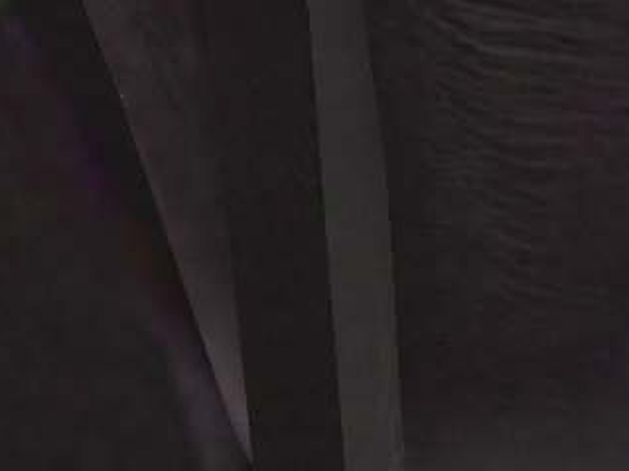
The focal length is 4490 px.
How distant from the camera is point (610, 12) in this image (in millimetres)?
898

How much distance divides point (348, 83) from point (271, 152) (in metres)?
0.022

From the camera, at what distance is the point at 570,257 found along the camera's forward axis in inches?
38.63

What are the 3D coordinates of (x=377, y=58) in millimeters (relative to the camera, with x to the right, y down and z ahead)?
(13, -37, 940)

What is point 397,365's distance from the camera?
1.026m

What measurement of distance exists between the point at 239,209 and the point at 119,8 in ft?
0.201

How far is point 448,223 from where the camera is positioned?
0.986 meters

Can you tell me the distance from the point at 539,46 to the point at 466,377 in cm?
14.0

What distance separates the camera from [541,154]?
95.2 centimetres

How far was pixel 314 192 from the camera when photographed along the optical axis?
3.076 ft

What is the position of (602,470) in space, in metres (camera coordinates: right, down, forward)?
(0.067, 0.055, 1.051)

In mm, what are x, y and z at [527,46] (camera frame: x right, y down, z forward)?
(44, -39, 920)

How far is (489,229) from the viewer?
38.73 inches

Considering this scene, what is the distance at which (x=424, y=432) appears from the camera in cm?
106.3

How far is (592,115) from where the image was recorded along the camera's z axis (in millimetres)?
932
